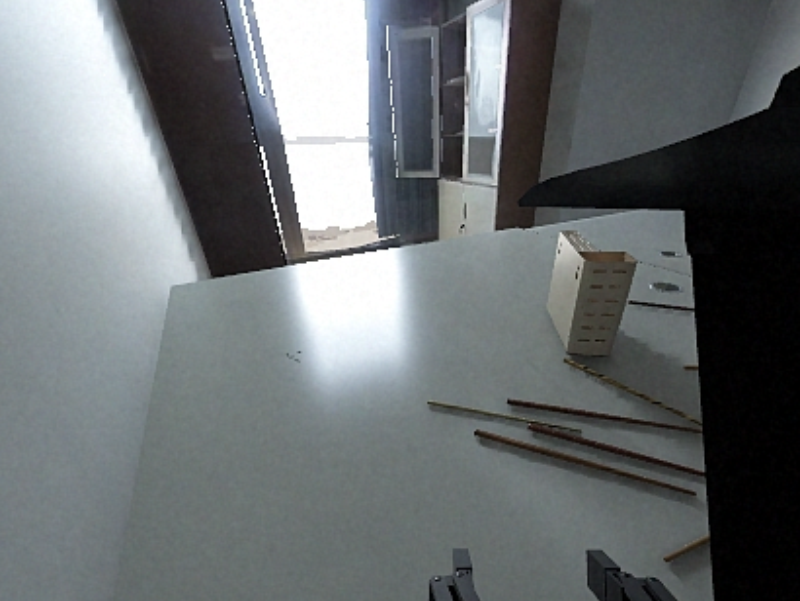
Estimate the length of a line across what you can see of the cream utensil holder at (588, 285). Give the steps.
Real span ≈ 16.7 cm
Opposite edges: (572, 353), (597, 251)
Apparent span = √((597 − 572)² + (353 − 251)²) = 105 px
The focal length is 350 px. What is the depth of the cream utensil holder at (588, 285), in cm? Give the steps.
Depth = focal length × real span / apparent span = 350 × 16.7 / 105 = 55.7 cm
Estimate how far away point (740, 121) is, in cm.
1.2
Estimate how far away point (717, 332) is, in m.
0.015
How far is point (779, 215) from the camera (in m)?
0.016
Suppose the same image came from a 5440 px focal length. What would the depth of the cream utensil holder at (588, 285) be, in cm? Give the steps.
Depth = focal length × real span / apparent span = 5440 × 16.7 / 105 = 865.2 cm
